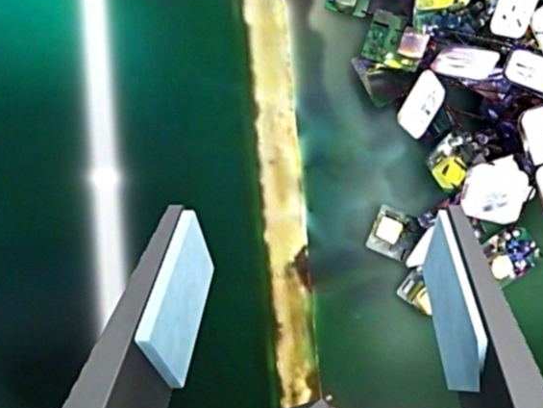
Give me the depth of the spot at (70, 95). -> ~14.7 in
Compute the depth of the spot at (145, 162) in camera coordinates. -> ~14.2 in
Work out how far the spot at (297, 334) is from the camera's viewpoint. -> ~13.1 in
The spot at (283, 125) closer than 6 in to the lens? Reply YES or NO. -> NO
What is the distance between the spot at (70, 95) and the spot at (297, 334), measured point to point? -> ~11.7 in
